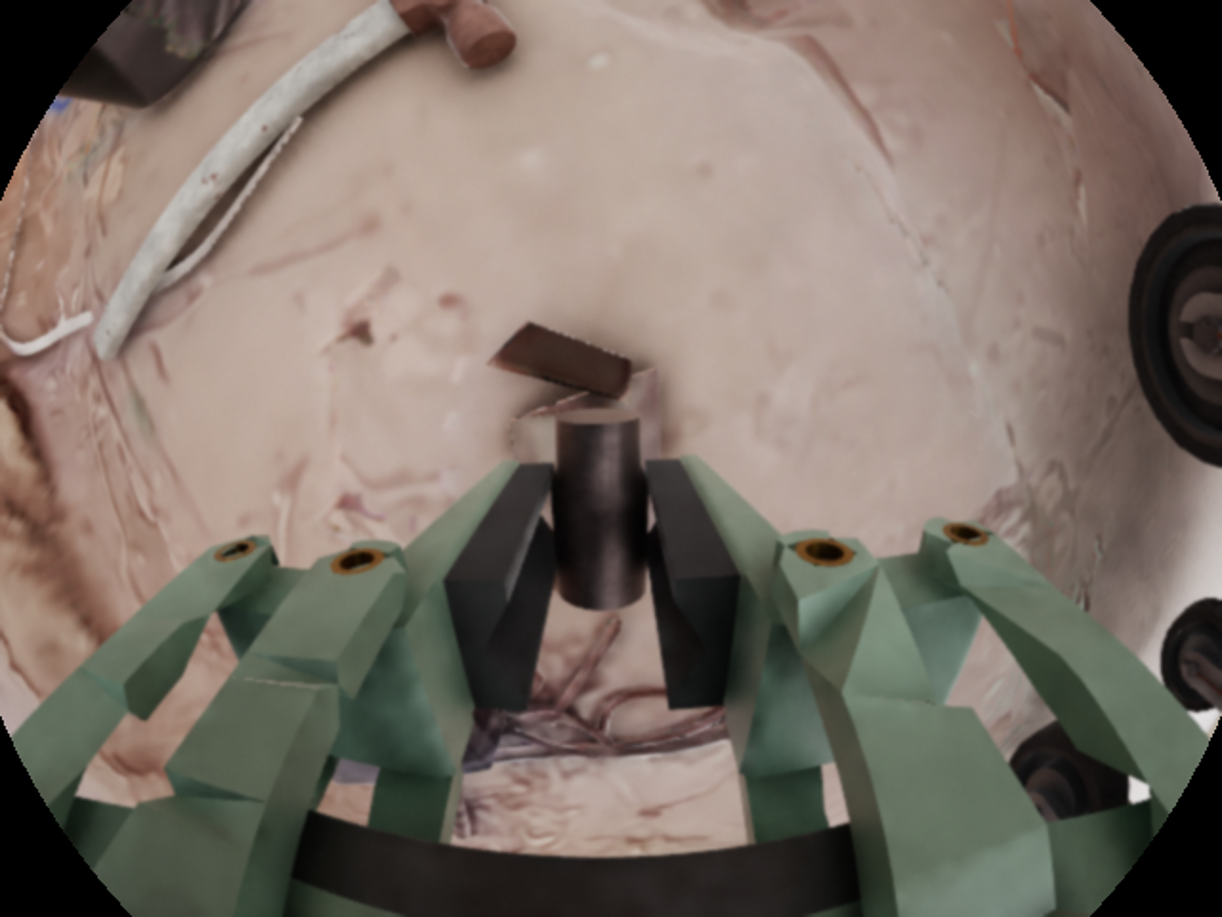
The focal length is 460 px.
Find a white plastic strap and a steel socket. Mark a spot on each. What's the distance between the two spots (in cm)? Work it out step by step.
White plastic strap: pixel (163, 279), depth ≈ 15.9 cm
Steel socket: pixel (583, 537), depth ≈ 8.5 cm
Offset across the image ≈ 28.1 cm
Depth offset = 15.9 − 8.5 = 7.4 cm
Straight-line distance = √(offset across the image² + depth offset²) = √(28.1² + 7.4²) = 29.1 cm
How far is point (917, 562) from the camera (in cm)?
4.5
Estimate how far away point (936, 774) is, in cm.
1.5
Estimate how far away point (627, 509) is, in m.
0.085
